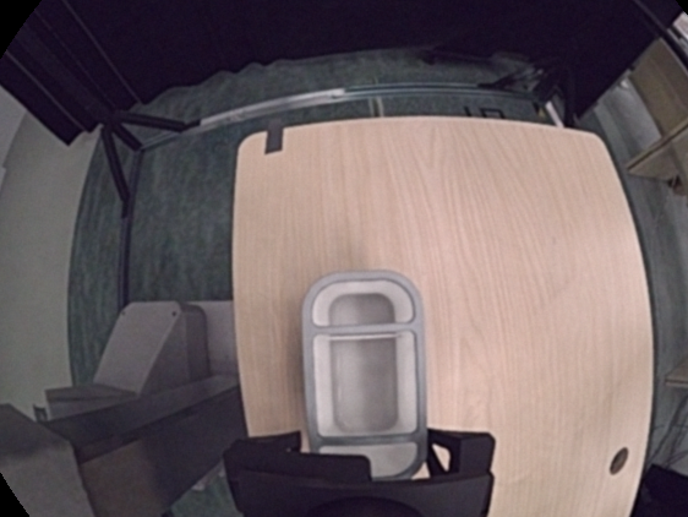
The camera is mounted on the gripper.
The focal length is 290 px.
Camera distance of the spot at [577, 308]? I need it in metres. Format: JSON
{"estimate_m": 0.271}
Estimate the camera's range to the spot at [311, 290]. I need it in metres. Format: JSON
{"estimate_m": 0.182}
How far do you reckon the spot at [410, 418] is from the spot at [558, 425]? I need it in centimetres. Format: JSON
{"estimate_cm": 23.0}
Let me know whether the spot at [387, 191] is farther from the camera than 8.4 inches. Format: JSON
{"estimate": true}
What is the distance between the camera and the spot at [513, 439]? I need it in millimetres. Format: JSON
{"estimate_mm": 242}
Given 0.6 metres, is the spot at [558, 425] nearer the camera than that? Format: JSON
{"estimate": true}
